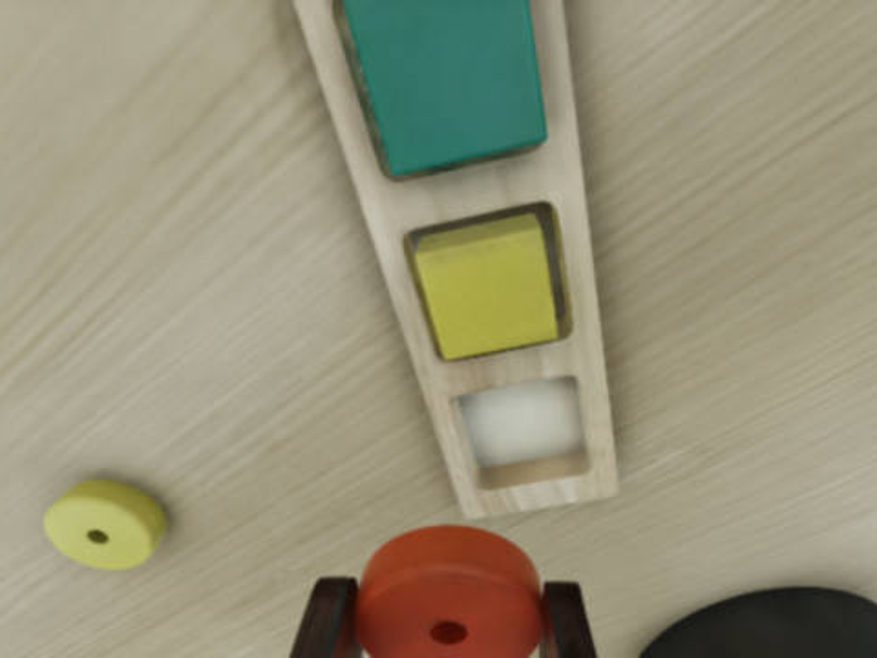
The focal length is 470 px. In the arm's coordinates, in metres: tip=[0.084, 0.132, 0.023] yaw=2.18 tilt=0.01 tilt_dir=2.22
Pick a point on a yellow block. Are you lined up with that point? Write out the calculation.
Yellow block: at (501, 280)
Going straight down, the gripper lands at: (457, 432)
Error right in the picture: about 0.012 m
Error up in the picture: about 0.051 m
Picture right, in the arm's axes = (cos(yaw), sin(yaw)) = (cos(2.18), sin(2.18)) = (-0.572, 0.820)
Picture up, in the arm's axes = (-sin(yaw), cos(yaw)) = (-0.820, -0.572)
Move = error right * picture right + error up * picture up = 0.012 * (-0.572, 0.820) + 0.051 * (-0.820, -0.572) = (-0.049, -0.019) m
New position = tip + move = (0.084, 0.132) + (-0.049, -0.019) = (0.035, 0.113) m
Distance to move = sqrt((-0.049)^2 + (-0.019)^2) = 0.053 m
Lined up (within 0.02 m)? 0.053 >= 0.02, so no
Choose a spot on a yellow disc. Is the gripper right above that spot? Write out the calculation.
Yellow disc: at (101, 516)
Going straight down, the gripper lands at: (457, 432)
Error right in the picture: about -0.124 m
Error up in the picture: about -0.038 m
Picture right, in the arm's axes = (cos(yaw), sin(yaw)) = (cos(2.18), sin(2.18)) = (-0.572, 0.820)
Picture up, in the arm's axes = (-sin(yaw), cos(yaw)) = (-0.820, -0.572)
Move = error right * picture right + error up * picture up = -0.124 * (-0.572, 0.820) + (-0.038) * (-0.820, -0.572) = (0.102, -0.080) m
New position = tip + move = (0.084, 0.132) + (0.102, -0.080) = (0.186, 0.052) m
Distance to move = sqrt(0.102^2 + (-0.080)^2) = 0.130 m
Lined up (within 0.02 m)? 0.130 >= 0.02, so no
